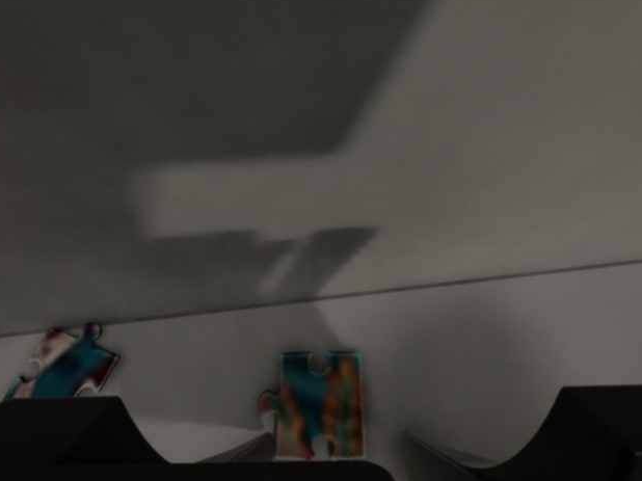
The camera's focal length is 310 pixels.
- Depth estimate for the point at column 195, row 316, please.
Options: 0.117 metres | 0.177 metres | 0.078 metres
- 0.177 metres
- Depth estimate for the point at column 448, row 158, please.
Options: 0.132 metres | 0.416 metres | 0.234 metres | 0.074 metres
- 0.074 metres
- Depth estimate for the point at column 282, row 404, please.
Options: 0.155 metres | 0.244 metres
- 0.155 metres
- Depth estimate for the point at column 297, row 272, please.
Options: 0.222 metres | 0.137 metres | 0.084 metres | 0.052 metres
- 0.137 metres
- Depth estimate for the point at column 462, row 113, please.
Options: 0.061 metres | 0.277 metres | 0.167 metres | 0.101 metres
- 0.061 metres
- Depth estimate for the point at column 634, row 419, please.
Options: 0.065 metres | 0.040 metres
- 0.040 metres
